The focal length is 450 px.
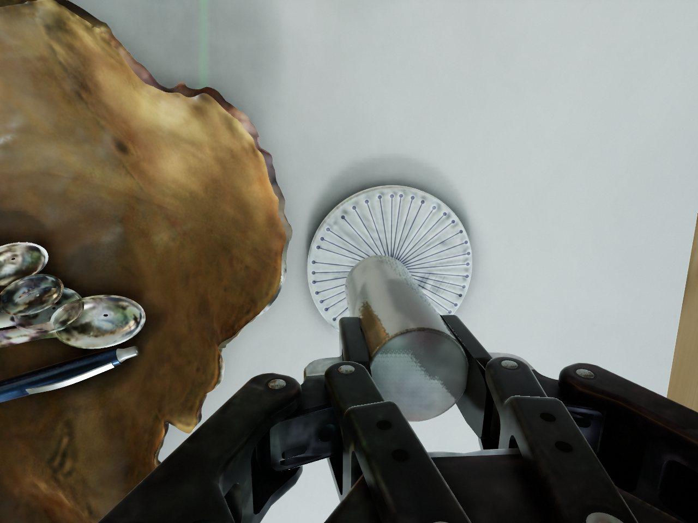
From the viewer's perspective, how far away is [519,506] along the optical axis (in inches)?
3.11

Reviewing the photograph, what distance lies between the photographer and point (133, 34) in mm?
241

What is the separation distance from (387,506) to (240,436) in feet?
0.119

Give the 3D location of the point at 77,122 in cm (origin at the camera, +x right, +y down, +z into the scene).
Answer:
(-13.5, -6.9, 22.5)

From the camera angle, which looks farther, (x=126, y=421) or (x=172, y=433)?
(x=172, y=433)

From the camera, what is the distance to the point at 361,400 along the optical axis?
0.105 meters

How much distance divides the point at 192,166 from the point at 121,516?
0.188 meters

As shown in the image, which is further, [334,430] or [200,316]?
[200,316]

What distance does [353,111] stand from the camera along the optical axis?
26.1 centimetres

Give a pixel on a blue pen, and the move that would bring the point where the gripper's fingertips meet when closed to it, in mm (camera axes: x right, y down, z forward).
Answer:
(43, 383), offset (-188, 39, 83)

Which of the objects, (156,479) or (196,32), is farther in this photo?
(196,32)

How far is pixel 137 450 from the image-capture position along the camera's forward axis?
25.8 centimetres

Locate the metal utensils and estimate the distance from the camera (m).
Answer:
(23, 300), 0.246 m

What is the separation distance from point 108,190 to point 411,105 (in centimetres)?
17.7

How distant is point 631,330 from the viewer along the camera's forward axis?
31.5 centimetres

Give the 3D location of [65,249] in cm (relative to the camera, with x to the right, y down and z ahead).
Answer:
(-15.9, -0.7, 25.2)

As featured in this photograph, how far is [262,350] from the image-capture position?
0.959 ft

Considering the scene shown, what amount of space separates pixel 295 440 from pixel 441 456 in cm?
3.8

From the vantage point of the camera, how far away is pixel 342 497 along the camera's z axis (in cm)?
10.5
